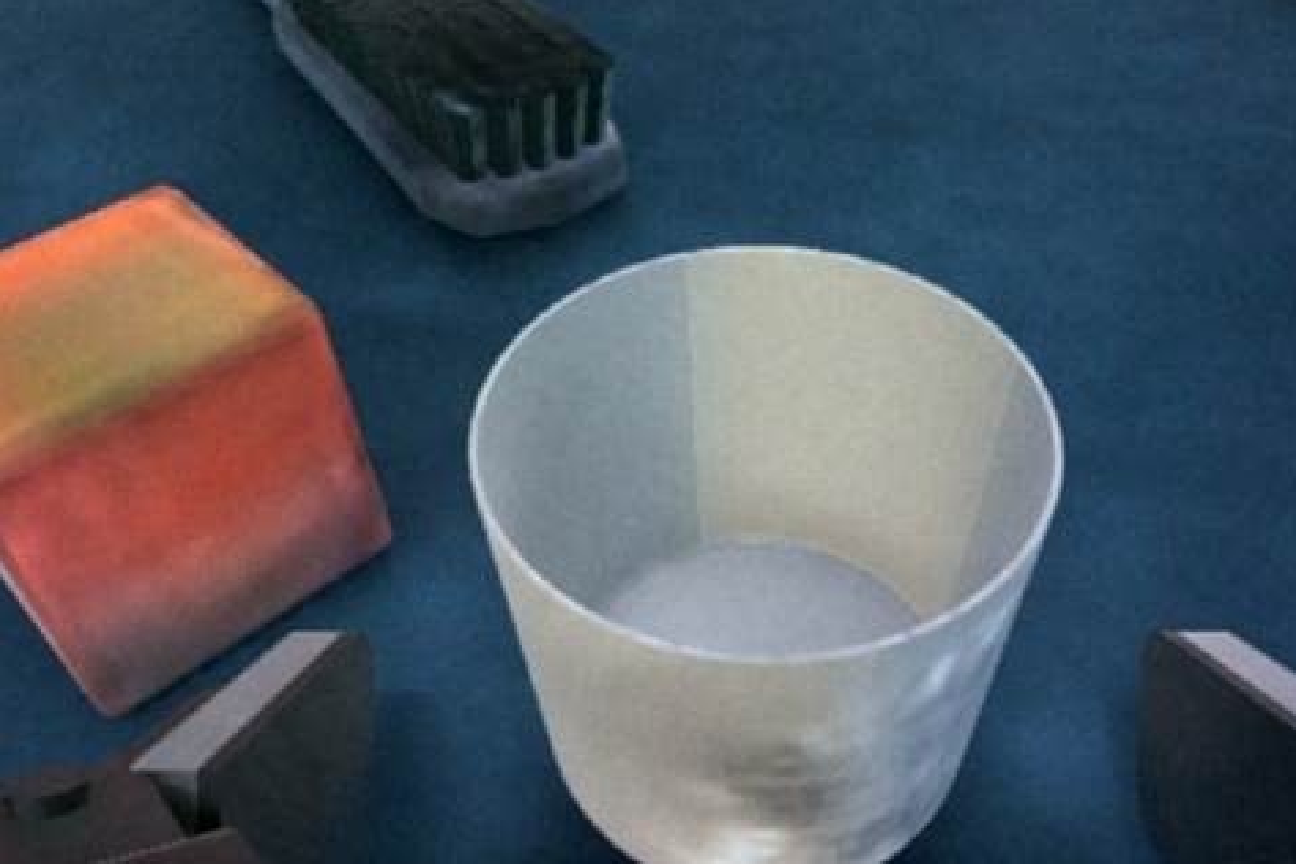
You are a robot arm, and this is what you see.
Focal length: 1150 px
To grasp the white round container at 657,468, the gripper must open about 5.0 cm.
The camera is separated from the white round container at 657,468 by 14.1 cm.
